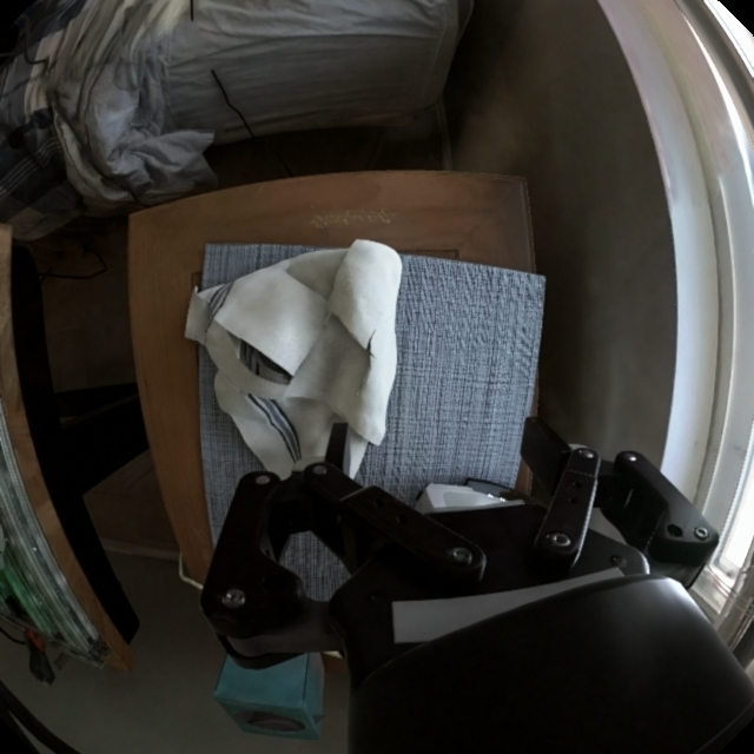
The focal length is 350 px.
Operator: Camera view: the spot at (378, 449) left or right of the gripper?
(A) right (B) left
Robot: (B) left
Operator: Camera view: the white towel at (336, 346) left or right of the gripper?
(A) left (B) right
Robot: (A) left
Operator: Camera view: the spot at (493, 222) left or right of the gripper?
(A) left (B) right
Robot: (B) right
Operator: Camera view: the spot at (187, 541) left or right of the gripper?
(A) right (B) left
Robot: (B) left
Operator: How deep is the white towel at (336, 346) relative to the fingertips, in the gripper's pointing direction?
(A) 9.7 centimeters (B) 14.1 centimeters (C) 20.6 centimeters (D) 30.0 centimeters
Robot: (A) 9.7 centimeters
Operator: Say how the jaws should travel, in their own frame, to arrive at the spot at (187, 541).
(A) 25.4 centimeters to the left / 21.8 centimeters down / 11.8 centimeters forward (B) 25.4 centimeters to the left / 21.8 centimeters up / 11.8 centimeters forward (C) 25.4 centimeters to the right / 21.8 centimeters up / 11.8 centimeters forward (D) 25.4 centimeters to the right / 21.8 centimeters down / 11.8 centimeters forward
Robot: (A) 25.4 centimeters to the left / 21.8 centimeters down / 11.8 centimeters forward
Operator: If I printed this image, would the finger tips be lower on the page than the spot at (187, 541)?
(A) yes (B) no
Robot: (B) no
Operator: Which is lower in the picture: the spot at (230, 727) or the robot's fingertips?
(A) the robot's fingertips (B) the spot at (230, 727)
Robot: (B) the spot at (230, 727)
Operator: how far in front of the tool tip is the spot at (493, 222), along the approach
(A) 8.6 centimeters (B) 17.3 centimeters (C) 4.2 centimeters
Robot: (B) 17.3 centimeters
